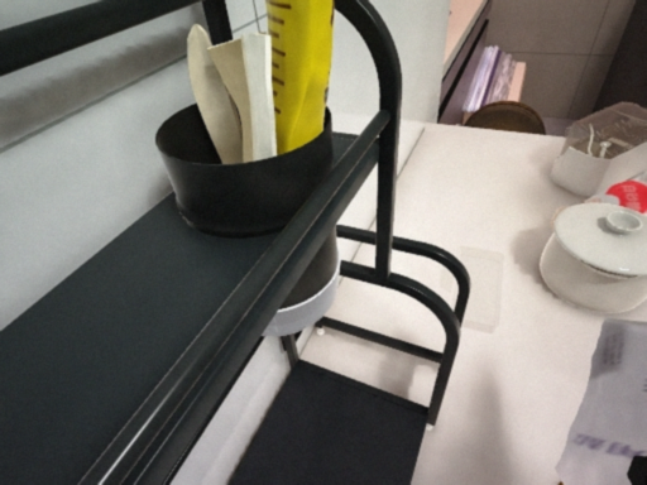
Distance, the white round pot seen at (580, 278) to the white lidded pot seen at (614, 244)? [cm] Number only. 5.7
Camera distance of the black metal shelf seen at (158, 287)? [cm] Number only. 15.2
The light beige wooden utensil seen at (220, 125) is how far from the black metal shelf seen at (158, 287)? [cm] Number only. 9.4
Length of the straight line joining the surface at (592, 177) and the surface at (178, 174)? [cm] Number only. 74.2
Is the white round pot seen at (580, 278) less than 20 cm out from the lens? no
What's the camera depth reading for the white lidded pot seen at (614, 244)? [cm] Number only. 47.2
